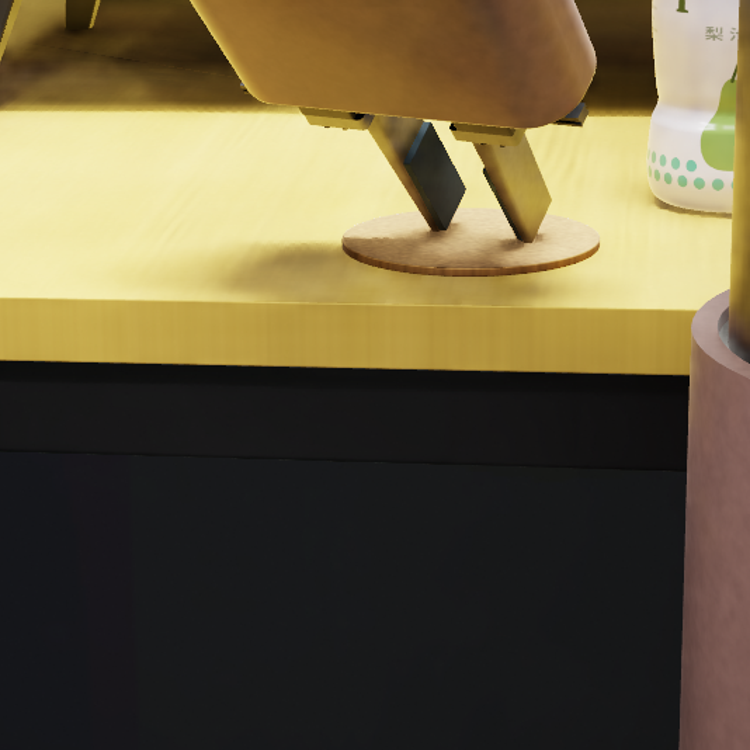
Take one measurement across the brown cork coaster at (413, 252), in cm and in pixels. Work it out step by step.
True span ≈ 10.0 cm
Opposite edges: (341, 242), (599, 242)
Span in the image = 599 - 341 = 258 px
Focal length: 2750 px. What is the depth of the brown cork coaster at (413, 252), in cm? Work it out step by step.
Distance = focal length × true span / span in the image = 2750 × 10.0 / 258 = 106.6 cm
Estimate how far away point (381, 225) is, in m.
1.103
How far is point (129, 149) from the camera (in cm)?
127.8
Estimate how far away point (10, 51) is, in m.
1.552
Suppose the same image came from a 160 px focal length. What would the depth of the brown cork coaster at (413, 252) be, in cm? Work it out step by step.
Distance = focal length × true span / span in the image = 160 × 10.0 / 258 = 6.2 cm
